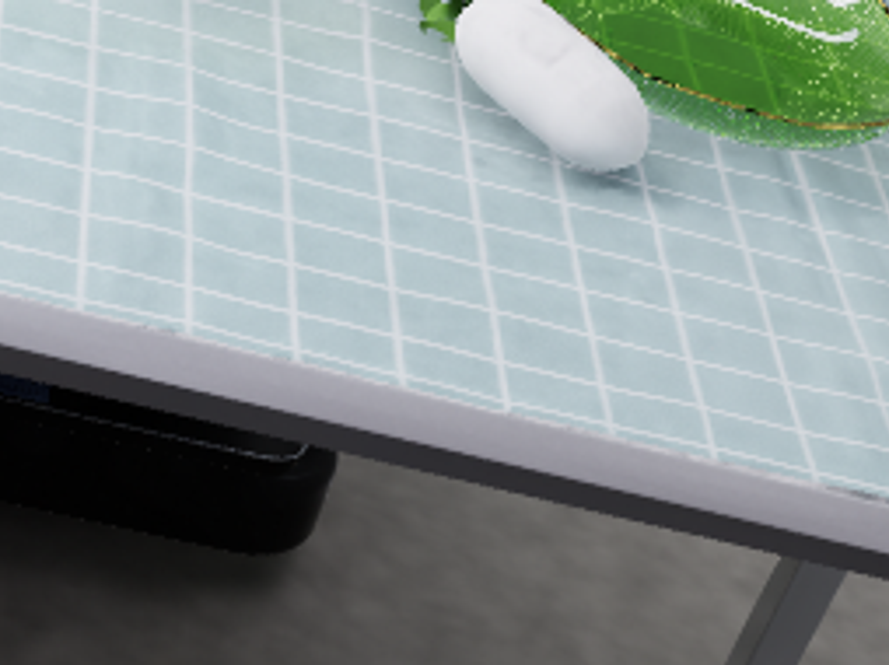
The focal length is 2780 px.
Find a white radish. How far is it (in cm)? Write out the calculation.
Pixel: (544, 92)
Edges: (506, 108), (576, 28)
Size in the image = sqrt((576 - 506)^2 + (108 - 28)^2) = 106 px
Real size ≈ 5.3 cm
Depth = focal length * real size / size in the image = 2780 * 5.3 / 106 = 139.0 cm
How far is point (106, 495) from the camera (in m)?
2.263
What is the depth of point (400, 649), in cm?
231.7
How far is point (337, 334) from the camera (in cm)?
120.8
